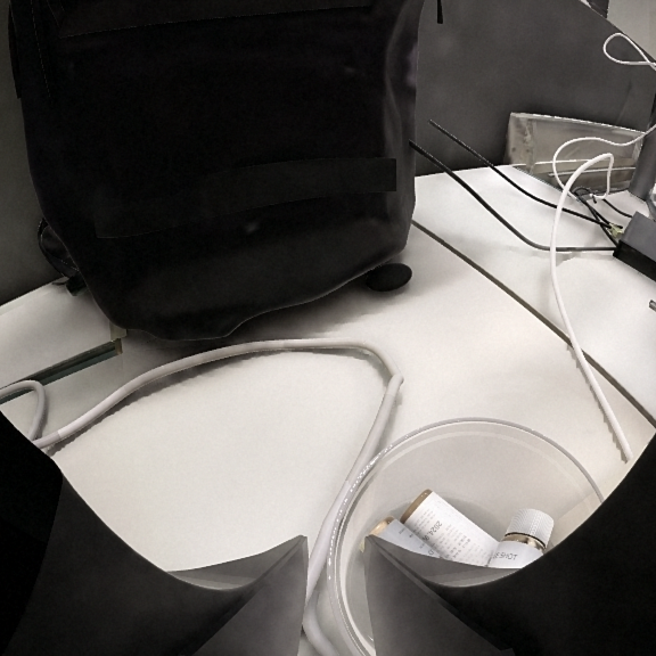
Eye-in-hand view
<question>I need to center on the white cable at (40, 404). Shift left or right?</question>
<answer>Left.</answer>
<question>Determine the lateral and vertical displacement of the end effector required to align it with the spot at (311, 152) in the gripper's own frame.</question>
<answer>Left: 0.016 meters; up: 0.143 meters.</answer>
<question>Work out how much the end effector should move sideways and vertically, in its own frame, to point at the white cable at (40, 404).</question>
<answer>Left: 0.224 meters; down: 0.025 meters.</answer>
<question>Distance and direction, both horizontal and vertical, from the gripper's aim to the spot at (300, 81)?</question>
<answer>Left: 0.024 meters; up: 0.198 meters.</answer>
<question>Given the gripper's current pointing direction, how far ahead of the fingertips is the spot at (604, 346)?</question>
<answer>Around 0.178 meters.</answer>
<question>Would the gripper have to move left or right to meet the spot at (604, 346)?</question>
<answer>Right.</answer>
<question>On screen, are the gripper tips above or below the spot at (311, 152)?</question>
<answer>Below.</answer>
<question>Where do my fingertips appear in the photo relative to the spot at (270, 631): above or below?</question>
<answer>Above.</answer>
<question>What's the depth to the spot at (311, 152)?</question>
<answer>Around 0.239 meters.</answer>
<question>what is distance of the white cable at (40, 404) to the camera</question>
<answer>Around 0.213 meters.</answer>
